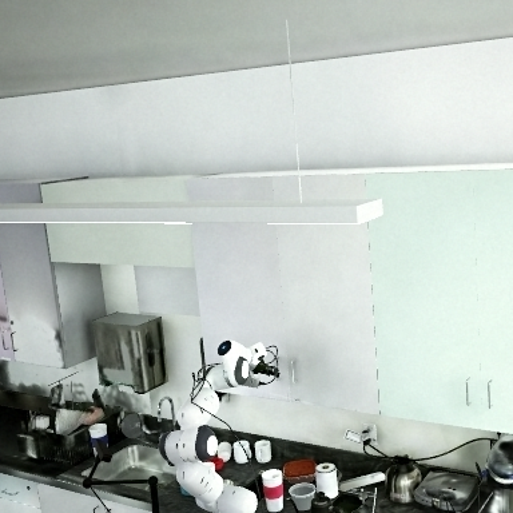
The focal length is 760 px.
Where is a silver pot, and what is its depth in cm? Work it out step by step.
Pixel: (397, 476)
Edge pixels: (402, 464), (402, 504)
Apparent span = 504 - 464 = 40 px
Real span: about 16.8 cm
Distance = focal length * real span / apparent span = 760 * 16.8 / 40 = 319.2 cm
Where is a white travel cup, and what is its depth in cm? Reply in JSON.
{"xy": [273, 504], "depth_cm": 325.8}
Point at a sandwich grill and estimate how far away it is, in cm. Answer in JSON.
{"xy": [462, 486], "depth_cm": 317.7}
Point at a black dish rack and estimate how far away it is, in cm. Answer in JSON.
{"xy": [60, 445], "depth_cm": 390.0}
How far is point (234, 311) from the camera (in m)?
3.341
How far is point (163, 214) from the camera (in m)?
2.113
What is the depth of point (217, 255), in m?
3.329
